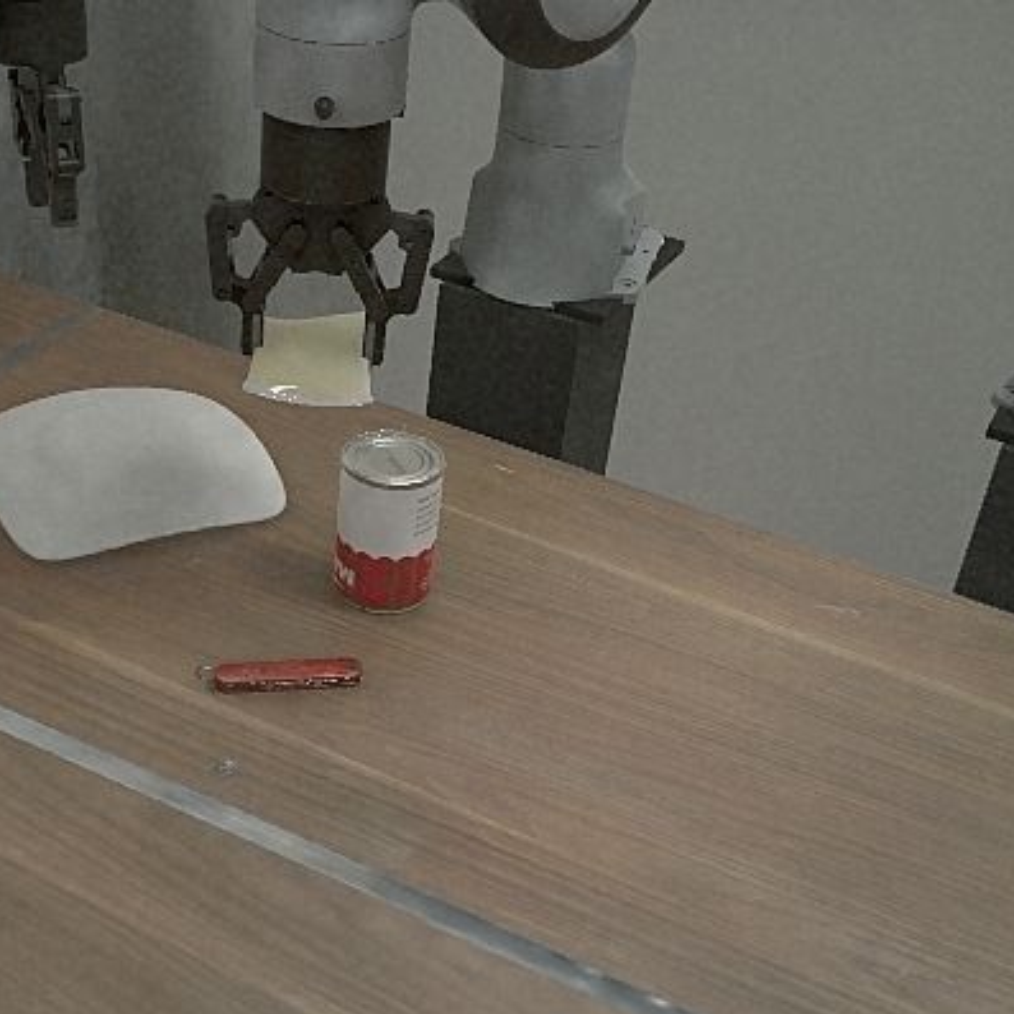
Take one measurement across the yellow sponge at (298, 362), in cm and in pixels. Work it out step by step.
True size ~ 7.3 cm
Edge pixels: (250, 365), (364, 358)
Apparent size = sqrt((364 - 250)**2 + (365 - 358)**2) = 114 px
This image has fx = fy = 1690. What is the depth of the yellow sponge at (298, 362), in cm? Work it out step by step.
Distance = focal length * true size / apparent size = 1690 * 7.3 / 114 = 108.2 cm
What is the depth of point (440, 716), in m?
1.02
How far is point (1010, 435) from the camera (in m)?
1.33
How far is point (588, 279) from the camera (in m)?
1.49
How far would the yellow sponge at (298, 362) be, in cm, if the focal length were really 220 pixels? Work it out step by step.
Distance = focal length * true size / apparent size = 220 * 7.3 / 114 = 14.1 cm
